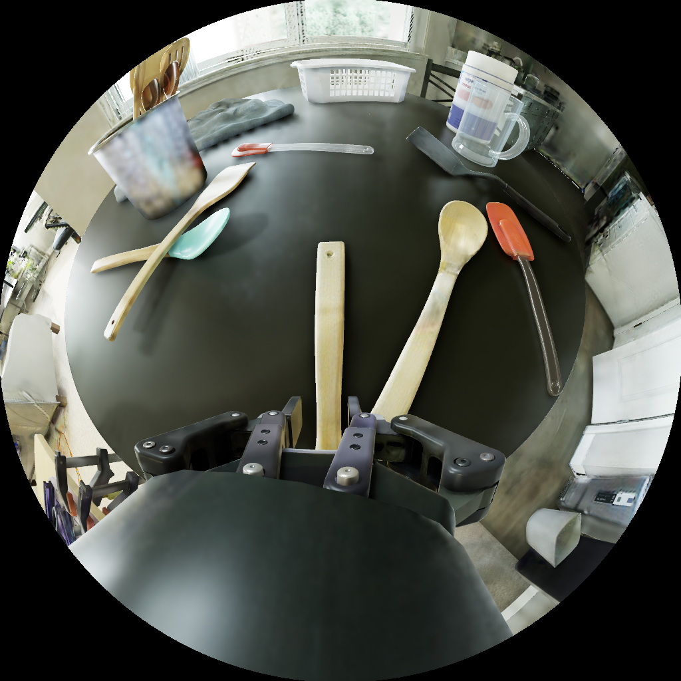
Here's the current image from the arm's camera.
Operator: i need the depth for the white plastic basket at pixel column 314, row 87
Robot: 0.317 metres
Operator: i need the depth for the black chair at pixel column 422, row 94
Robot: 0.620 metres
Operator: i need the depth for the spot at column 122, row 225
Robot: 0.252 metres
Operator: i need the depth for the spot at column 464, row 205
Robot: 0.233 metres
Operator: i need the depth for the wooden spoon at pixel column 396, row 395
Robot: 0.169 metres
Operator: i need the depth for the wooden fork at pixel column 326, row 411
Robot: 0.167 metres
